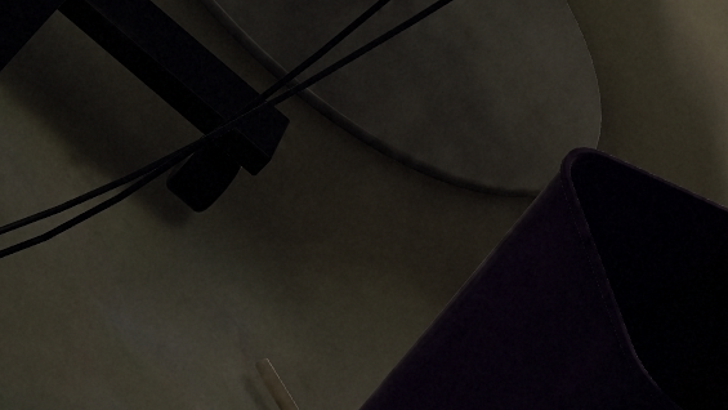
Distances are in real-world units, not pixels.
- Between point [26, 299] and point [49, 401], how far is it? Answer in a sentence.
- Taking depth into account, point [49, 401] and point [26, 299] are 0.3 feet apart.
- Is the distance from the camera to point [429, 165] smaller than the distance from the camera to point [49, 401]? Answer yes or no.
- no
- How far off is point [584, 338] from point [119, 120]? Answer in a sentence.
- The actual distance between point [119, 120] and point [584, 338] is close to 2.2 feet.
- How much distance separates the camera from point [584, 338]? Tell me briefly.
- Point [584, 338] is at a depth of 8.3 feet.
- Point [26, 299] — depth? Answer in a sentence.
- The estimated depth of point [26, 299] from the camera is 9.4 feet.
